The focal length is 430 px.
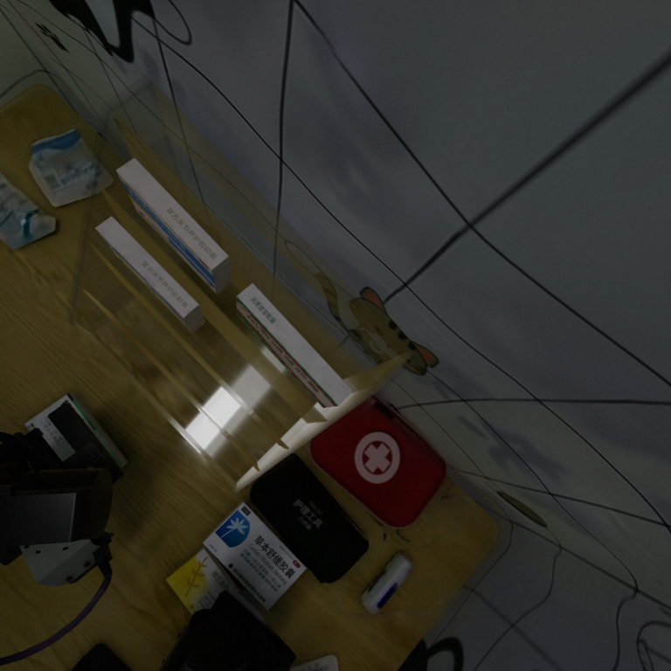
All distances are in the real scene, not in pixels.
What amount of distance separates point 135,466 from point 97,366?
0.498 ft

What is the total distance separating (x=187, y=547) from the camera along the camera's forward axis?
0.599 meters

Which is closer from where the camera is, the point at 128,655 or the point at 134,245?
the point at 134,245

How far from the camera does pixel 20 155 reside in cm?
63.4

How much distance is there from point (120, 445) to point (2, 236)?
0.344 meters

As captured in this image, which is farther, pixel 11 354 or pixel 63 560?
pixel 11 354

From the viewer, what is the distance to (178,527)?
0.600 m

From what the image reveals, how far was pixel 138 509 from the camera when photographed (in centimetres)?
59.6

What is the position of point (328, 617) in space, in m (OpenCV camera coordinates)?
(-0.009, 0.404, 0.613)

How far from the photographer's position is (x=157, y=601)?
1.918 feet

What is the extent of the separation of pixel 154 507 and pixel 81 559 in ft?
0.567

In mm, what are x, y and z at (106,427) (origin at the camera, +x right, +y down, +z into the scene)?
(-323, 130, 603)

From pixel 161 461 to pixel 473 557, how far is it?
1.598 ft

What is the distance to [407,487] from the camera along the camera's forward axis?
0.608 metres

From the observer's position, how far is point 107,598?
577 mm

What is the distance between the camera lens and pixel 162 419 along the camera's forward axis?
0.615m

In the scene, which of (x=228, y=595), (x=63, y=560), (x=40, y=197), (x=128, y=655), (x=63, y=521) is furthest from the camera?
(x=40, y=197)
